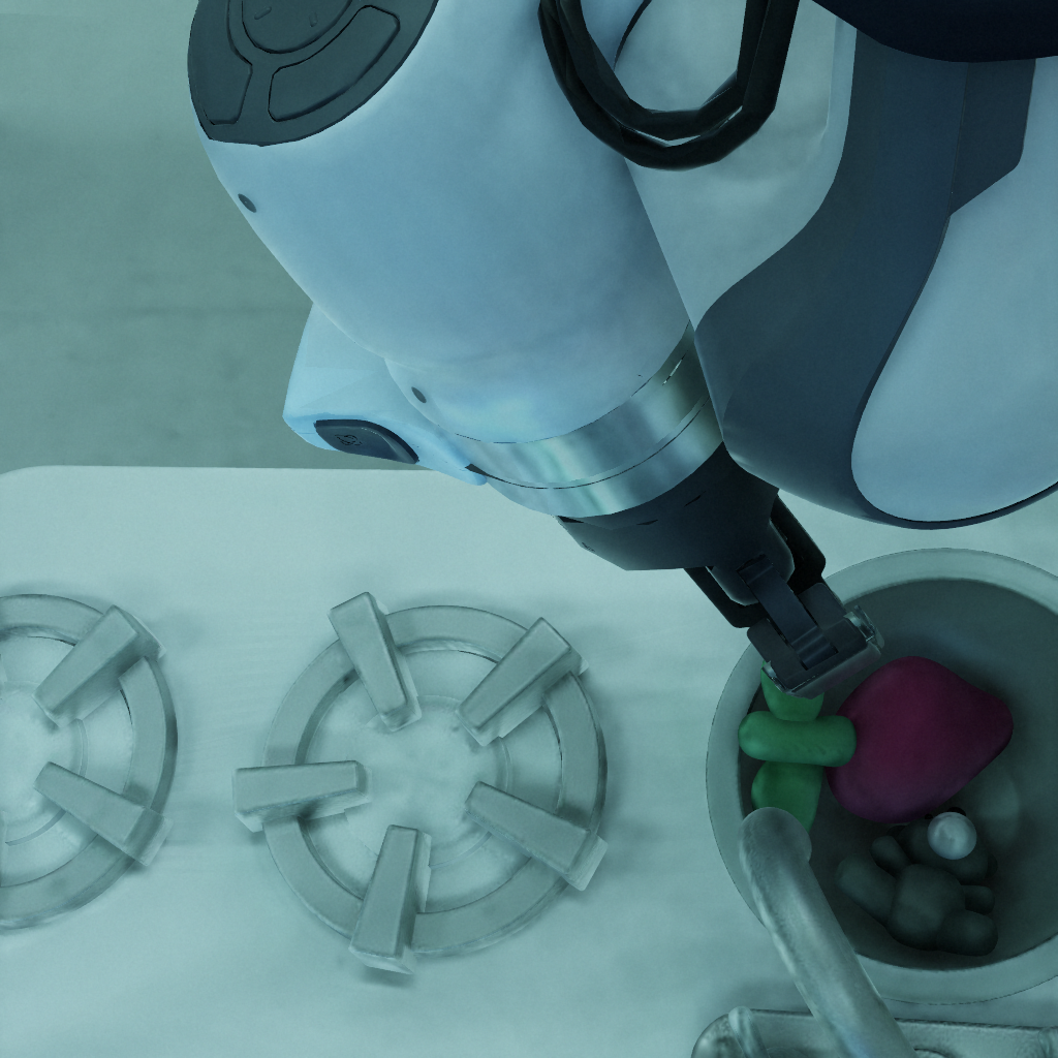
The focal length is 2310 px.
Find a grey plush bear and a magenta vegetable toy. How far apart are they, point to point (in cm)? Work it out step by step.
Grey plush bear: at (937, 883), depth ~ 82.6 cm
Magenta vegetable toy: at (887, 766), depth ~ 83.5 cm
Difference across the image ~ 4.5 cm
Depth difference = 83.5 - 82.6 = 0.9 cm
Total distance = sqrt(difference across the image**2 + depth difference**2) = sqrt(4.5**2 + 0.9**2) = 4.6 cm
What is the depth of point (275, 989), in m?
0.846
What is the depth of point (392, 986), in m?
0.836
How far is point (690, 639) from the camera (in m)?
0.856
